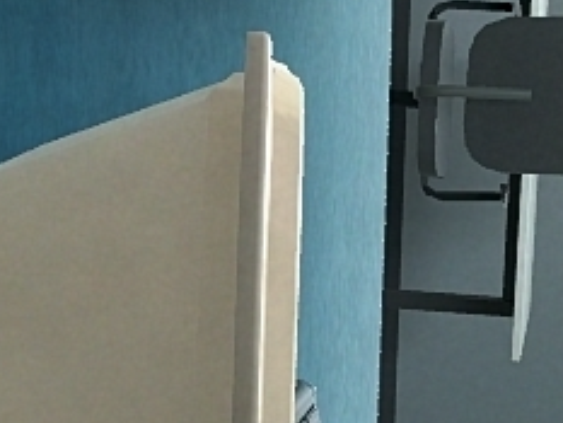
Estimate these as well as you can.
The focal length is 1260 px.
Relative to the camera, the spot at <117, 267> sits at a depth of 16.1 centimeters.
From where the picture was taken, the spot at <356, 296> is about 92.0 centimeters away.
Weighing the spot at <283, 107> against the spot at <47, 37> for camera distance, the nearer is the spot at <283, 107>.
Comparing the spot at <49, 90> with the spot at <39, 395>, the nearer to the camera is the spot at <39, 395>.
